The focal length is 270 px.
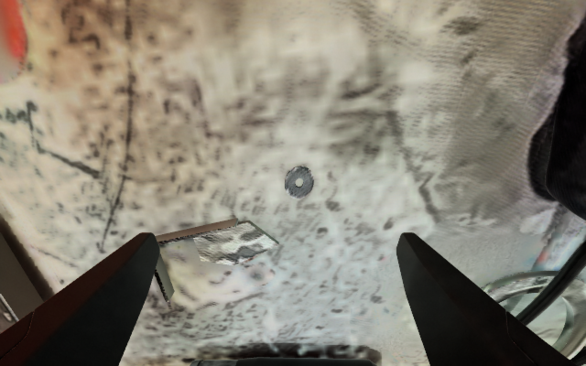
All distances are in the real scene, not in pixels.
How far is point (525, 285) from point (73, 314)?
27.9cm

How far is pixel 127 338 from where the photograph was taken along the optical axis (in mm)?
83

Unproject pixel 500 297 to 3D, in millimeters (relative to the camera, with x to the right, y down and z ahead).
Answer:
(165, 91, 215)

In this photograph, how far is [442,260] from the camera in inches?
3.16

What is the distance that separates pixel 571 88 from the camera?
160 mm

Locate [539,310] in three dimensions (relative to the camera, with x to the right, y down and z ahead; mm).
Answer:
(185, 96, 203)

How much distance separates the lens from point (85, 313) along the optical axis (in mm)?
67

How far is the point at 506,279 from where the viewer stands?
0.700ft

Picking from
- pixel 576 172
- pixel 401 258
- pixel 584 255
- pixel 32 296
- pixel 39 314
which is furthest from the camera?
pixel 32 296

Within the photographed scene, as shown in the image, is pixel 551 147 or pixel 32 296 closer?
pixel 551 147

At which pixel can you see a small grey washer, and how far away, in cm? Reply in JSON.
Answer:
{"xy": [303, 189], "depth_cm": 18.7}

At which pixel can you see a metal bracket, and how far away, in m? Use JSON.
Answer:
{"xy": [247, 236], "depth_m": 0.199}

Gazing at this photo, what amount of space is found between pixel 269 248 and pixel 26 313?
0.613 feet

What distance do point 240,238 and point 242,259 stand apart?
0.062 ft

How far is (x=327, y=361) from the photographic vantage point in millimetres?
236

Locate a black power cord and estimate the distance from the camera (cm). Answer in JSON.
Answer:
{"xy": [548, 292], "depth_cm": 19.8}

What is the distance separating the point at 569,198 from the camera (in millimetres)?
159

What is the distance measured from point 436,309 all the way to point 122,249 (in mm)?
95

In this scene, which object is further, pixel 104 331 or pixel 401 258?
pixel 401 258

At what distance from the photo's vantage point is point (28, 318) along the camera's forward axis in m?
0.062
